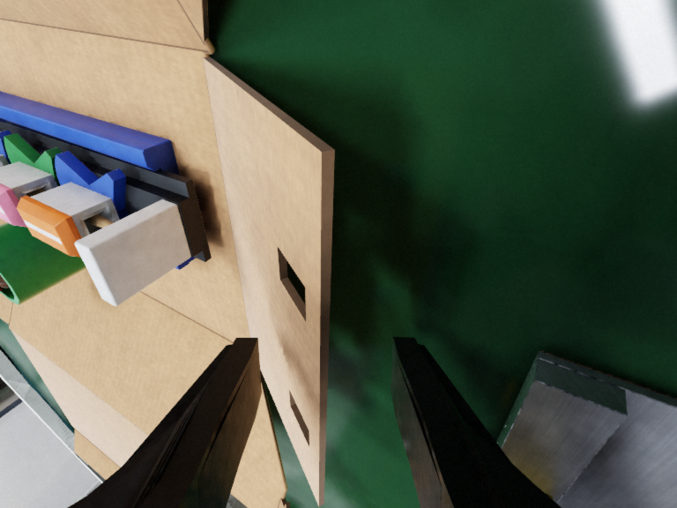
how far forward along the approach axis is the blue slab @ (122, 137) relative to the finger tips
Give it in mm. About 49 mm
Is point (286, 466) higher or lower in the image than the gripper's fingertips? Lower
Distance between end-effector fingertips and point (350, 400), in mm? About 84 mm
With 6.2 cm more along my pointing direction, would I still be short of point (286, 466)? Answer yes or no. Yes
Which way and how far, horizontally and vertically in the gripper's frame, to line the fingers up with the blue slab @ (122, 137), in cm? 8.8 cm left, 7.5 cm up
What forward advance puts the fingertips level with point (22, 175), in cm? About 6.2 cm
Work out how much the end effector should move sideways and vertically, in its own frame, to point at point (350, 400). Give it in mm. 11 mm right, 62 mm down
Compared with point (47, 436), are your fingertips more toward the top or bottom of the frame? Top
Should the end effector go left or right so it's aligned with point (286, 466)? Left
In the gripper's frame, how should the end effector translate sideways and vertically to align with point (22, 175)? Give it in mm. 145 mm left, 58 mm up
